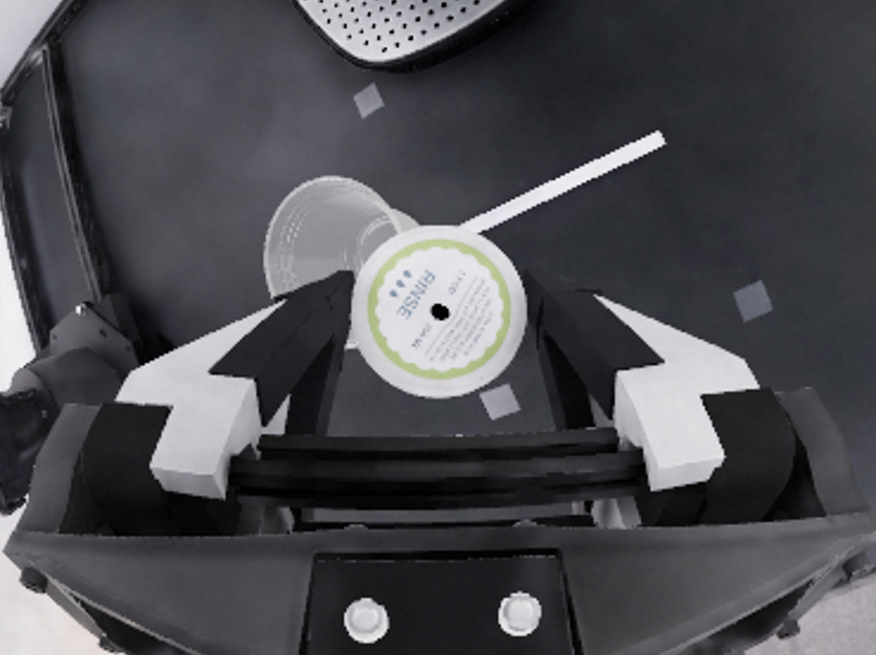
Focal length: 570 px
### remaining fingertip advance to the perforated tray near (x=371, y=53), in cm? Just the number.
21.4

### How far must the arm move sideways so the gripper is aligned with the perforated tray near (x=371, y=53), in cm? Just the number. Use signs: + is right.
-4.1

